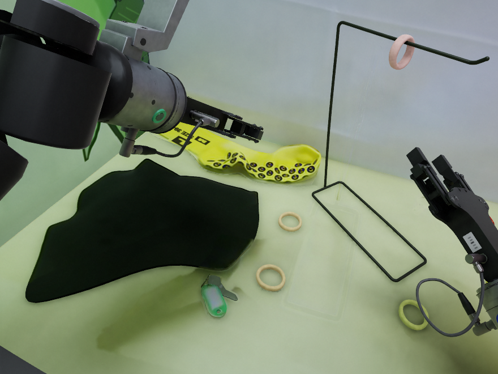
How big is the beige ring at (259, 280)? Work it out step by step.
True span ≈ 4.1 cm
Edges: (260, 267), (281, 288)
Span in the image = sqrt((281 - 260)^2 + (288 - 267)^2) = 30 px
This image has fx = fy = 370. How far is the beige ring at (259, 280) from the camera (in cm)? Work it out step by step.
Distance = focal length * true span / span in the image = 370 * 4.1 / 30 = 50.6 cm
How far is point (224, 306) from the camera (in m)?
0.453
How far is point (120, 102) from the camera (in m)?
0.265
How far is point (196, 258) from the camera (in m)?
0.500
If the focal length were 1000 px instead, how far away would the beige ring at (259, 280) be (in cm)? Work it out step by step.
Distance = focal length * true span / span in the image = 1000 * 4.1 / 30 = 136.7 cm
